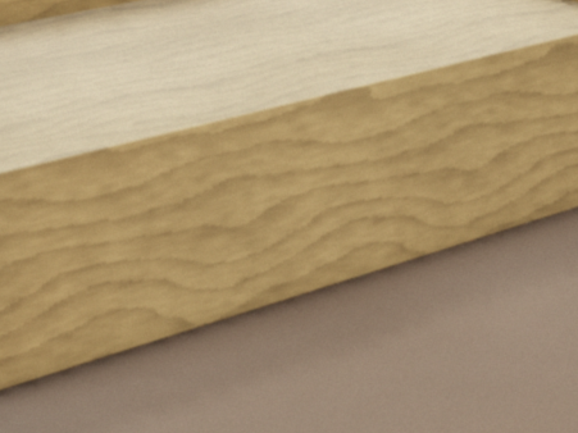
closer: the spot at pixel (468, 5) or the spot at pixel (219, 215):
spot at pixel (219, 215)
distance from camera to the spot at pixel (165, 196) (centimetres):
39.5
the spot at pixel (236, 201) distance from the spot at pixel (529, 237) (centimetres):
8.0
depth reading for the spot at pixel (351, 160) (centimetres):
42.5
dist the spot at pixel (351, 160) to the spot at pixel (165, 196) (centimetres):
4.6
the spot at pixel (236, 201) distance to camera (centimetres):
40.7
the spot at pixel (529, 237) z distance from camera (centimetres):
45.8
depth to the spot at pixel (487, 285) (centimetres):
43.1
